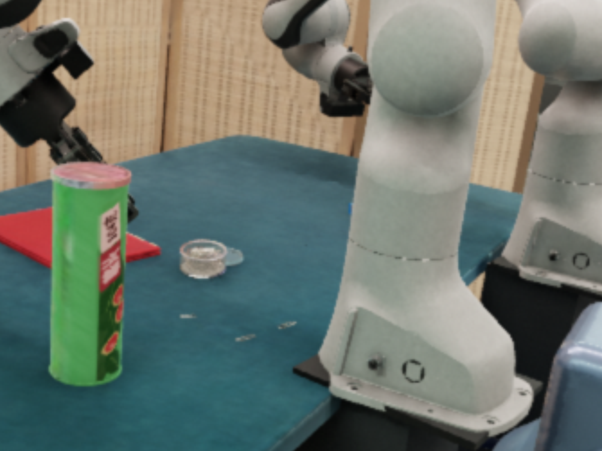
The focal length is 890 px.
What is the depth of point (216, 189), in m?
1.550
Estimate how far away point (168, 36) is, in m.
2.131
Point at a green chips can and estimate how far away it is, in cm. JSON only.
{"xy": [99, 313], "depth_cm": 81.9}
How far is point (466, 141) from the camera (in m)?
0.869
